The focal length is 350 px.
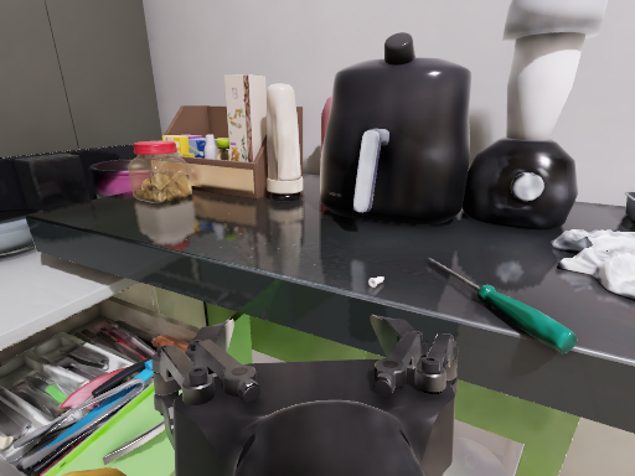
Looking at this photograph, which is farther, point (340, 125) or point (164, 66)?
point (164, 66)

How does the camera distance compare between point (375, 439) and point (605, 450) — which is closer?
point (375, 439)

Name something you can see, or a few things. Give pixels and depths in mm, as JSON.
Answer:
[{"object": "white rag", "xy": [598, 254], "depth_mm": 438}, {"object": "mixer grinder", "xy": [545, 61], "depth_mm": 530}, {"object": "air fryer", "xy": [371, 170], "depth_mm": 522}, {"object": "cream cylinder", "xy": [288, 175], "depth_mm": 720}, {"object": "blue utensil", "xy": [87, 419], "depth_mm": 510}, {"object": "tall carton", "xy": [252, 108], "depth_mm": 720}]

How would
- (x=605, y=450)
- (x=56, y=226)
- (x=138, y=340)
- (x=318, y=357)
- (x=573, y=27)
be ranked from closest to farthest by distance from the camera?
(x=573, y=27)
(x=56, y=226)
(x=138, y=340)
(x=318, y=357)
(x=605, y=450)

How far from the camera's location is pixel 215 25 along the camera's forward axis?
40.21 inches

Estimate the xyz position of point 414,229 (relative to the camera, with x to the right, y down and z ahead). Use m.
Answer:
(0.163, -0.014, 0.583)

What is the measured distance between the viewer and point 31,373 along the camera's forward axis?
0.635m

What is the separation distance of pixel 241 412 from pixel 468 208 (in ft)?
2.033

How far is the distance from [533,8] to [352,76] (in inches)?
10.81

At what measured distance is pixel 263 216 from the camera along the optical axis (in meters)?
0.647

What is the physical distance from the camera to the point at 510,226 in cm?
59.3

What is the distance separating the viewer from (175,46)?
3.632 ft

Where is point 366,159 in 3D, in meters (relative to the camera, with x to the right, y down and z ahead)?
(0.074, -0.119, 0.524)

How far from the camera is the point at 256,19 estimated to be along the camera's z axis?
0.960 meters

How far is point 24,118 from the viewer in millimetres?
881

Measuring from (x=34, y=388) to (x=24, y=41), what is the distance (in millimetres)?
821

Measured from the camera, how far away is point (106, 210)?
67.6 cm

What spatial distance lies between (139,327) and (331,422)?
2.545ft
